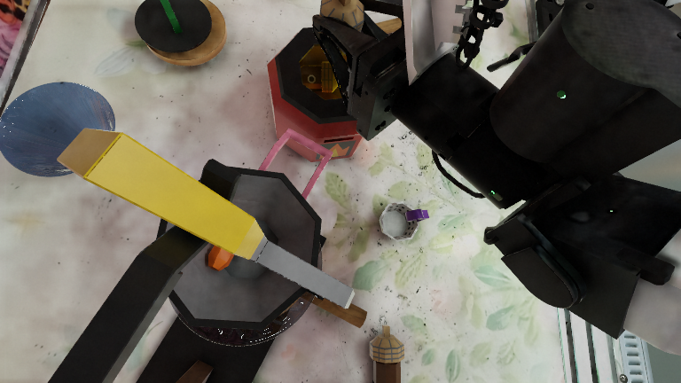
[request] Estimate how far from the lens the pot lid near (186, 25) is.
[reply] Around 38.0 cm.
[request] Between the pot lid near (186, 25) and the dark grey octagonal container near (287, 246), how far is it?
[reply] Looks like 34.2 cm.
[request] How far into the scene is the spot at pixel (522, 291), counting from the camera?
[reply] It's about 40.6 cm away.
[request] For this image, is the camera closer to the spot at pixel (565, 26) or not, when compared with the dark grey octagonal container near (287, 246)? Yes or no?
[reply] Yes.
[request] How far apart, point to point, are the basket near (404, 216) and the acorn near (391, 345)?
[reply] Straight line: 15.3 cm.
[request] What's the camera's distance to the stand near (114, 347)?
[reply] I'd say 7.1 cm.
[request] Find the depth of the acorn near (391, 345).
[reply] 33.2 cm from the camera.
